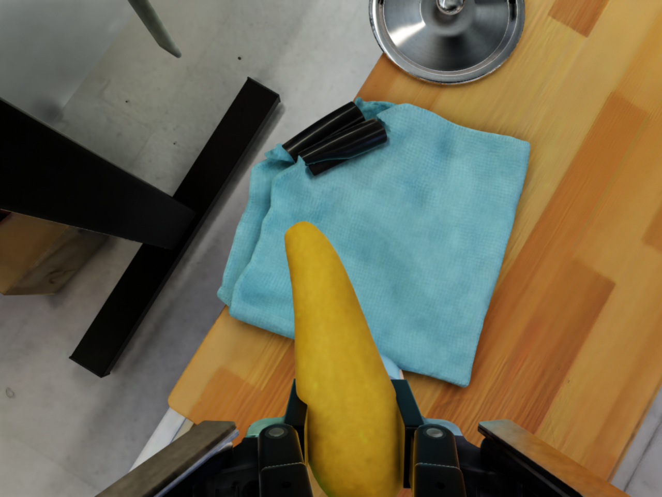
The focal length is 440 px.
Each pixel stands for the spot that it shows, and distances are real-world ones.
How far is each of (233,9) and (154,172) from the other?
363mm

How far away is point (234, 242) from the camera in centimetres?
26.3

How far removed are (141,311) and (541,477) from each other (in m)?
0.784

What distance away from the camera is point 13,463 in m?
0.800

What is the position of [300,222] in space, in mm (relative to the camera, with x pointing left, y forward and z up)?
(12, 175, 10)

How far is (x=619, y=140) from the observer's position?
10.85 inches

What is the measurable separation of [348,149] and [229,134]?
625 millimetres

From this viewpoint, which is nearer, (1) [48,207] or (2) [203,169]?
(1) [48,207]

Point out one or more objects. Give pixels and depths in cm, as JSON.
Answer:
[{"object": "yellow squash", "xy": [351, 363], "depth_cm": 15.3}]

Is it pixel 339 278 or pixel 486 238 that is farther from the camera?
pixel 486 238

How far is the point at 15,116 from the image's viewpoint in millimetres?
335

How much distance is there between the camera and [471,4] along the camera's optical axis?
0.913 feet

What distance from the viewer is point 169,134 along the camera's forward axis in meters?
0.859

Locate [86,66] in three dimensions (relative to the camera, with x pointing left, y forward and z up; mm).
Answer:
(484, 870, 360)

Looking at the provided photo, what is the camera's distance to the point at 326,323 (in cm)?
15.7

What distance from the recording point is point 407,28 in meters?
0.279

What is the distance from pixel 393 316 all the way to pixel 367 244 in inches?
1.74

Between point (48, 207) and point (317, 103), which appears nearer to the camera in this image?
point (48, 207)
